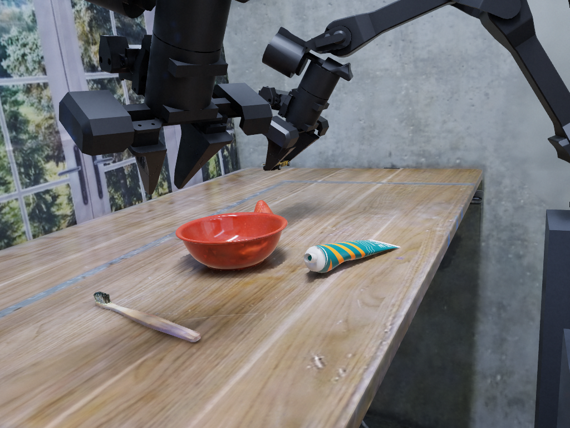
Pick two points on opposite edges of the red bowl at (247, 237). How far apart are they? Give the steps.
Real span ~ 13.4 cm
Opposite edges: (184, 245), (279, 237)
Span in the image = sqrt((279 - 184)**2 + (245 - 237)**2) = 95 px
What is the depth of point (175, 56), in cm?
40.4
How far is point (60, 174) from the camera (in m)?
1.037
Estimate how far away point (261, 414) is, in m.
0.405
